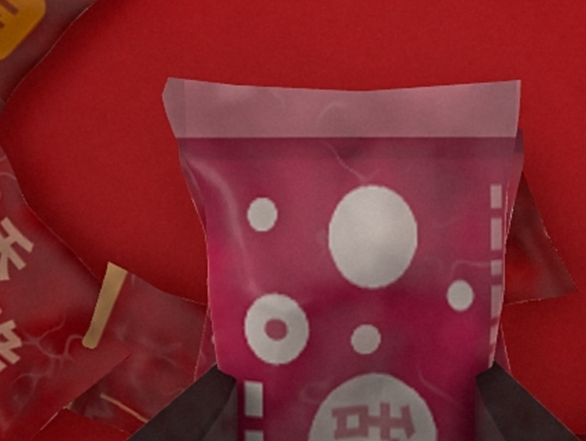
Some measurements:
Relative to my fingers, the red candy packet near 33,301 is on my left.
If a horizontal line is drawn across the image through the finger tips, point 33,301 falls above it.
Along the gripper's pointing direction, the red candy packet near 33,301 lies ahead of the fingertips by 4.0 centimeters.
